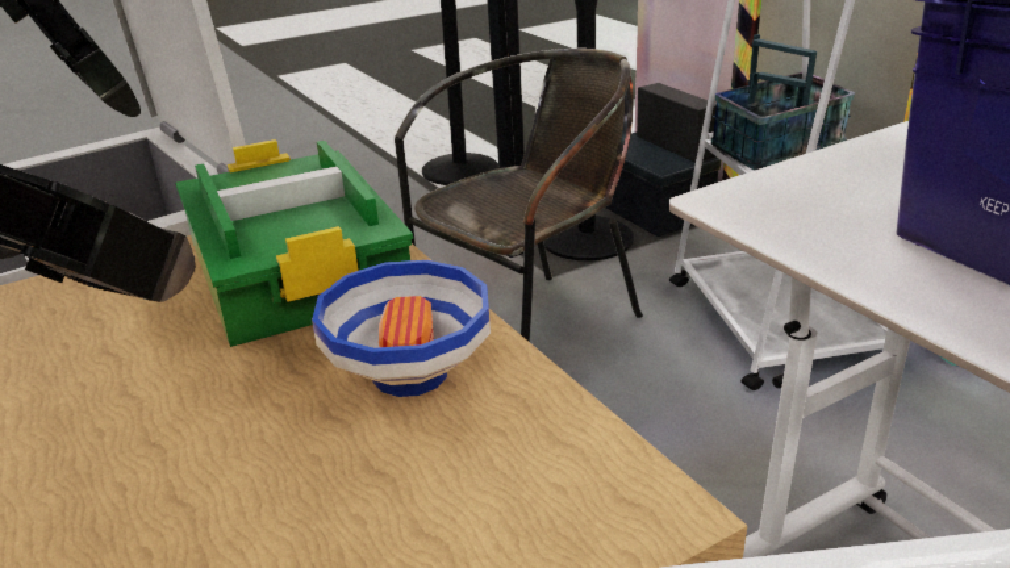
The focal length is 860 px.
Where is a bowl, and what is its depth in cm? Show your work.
Position in the image: (337, 324)
Opposite edges: (314, 334), (489, 323)
Apparent size = √((489 − 314)² + (334 − 323)²) = 175 px
Physical size ≈ 11.3 cm
Depth = focal length × physical size ÷ apparent size = 860 × 11.3 ÷ 175 = 55.5 cm
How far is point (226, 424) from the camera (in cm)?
56.8
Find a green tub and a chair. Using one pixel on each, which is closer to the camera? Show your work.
Green tub: pixel (289, 247), depth ≈ 61.9 cm
Chair: pixel (580, 99), depth ≈ 228.4 cm
Depths: 61.9 < 228.4
Answer: green tub
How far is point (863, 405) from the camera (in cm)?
199.3
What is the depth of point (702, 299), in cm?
243.2
